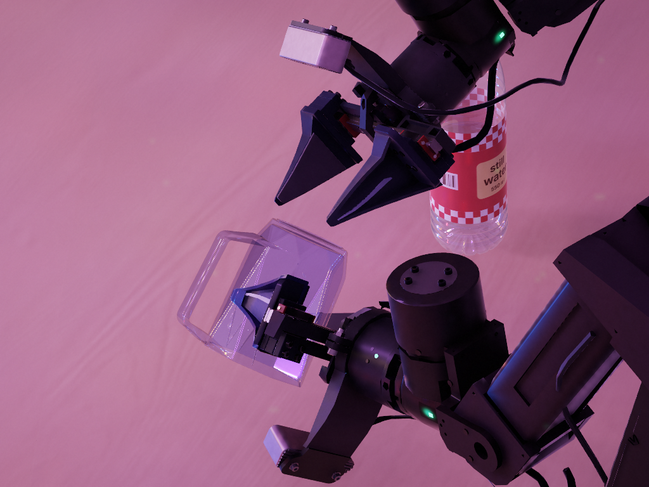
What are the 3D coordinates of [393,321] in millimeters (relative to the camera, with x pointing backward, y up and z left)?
(-1682, -52, -45)

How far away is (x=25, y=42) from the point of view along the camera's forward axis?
2.369 m

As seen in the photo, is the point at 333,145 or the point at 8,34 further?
the point at 8,34

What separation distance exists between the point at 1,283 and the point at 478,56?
1.590ft

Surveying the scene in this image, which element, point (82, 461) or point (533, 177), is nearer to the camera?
point (82, 461)

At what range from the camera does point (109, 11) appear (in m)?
2.403

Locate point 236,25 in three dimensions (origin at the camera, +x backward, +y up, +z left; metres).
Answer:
(-2.372, 0.202, 0.082)

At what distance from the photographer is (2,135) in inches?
88.84

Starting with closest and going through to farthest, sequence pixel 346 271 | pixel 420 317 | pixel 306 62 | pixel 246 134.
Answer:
pixel 420 317
pixel 306 62
pixel 346 271
pixel 246 134

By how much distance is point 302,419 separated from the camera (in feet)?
6.383

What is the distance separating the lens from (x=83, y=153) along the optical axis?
7.313 ft

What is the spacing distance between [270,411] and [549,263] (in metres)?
0.278

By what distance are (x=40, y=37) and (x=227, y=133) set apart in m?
0.244

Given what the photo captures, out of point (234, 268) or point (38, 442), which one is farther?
point (234, 268)

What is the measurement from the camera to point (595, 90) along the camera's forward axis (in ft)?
7.412

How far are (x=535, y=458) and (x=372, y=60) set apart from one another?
334 millimetres

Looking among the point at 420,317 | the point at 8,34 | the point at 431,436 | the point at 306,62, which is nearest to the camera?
the point at 420,317

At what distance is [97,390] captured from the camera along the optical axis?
1.985 m

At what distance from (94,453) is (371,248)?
315 mm

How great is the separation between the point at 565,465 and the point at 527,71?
20.01 inches

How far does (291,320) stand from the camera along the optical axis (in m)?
1.724

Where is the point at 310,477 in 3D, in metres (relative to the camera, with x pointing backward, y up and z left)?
(-1.786, -0.164, 0.010)

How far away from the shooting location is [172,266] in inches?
82.64
